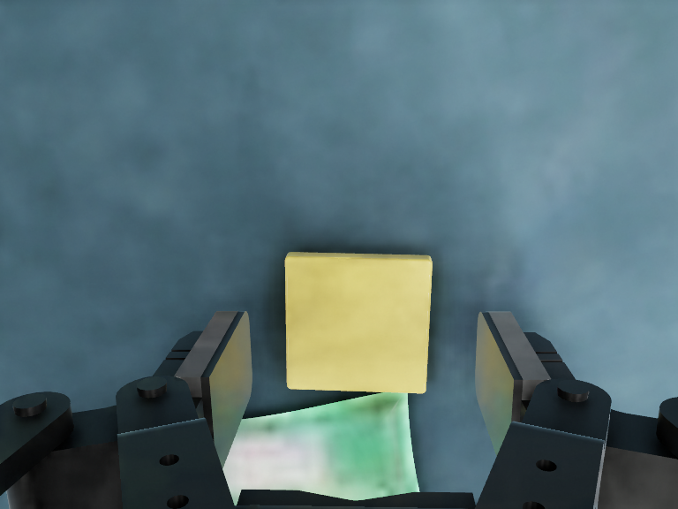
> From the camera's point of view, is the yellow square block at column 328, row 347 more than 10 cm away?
yes
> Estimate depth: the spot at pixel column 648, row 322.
16.4 cm
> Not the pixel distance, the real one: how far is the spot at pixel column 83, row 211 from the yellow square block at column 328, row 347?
7.0 cm
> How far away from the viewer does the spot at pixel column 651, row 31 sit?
14.6 cm
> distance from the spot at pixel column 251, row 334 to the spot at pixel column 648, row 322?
9.9 cm
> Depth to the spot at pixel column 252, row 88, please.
15.4 cm
